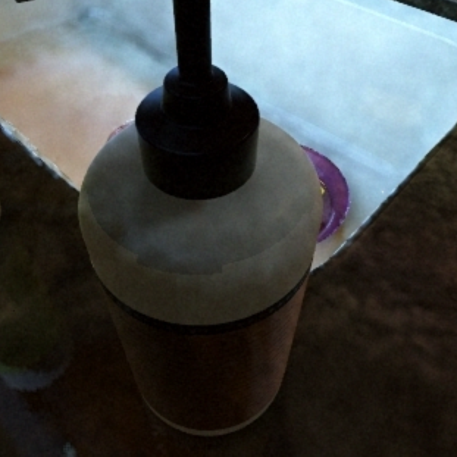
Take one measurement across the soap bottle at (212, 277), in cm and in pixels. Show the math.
Real size ~ 5.5 cm
Endpoints: (98, 281), (310, 274)
Size in the image = sqrt((310 - 98)**2 + (281 - 274)**2) = 212 px
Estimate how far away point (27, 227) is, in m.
0.264
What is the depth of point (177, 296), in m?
0.104
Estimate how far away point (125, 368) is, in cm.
20.9
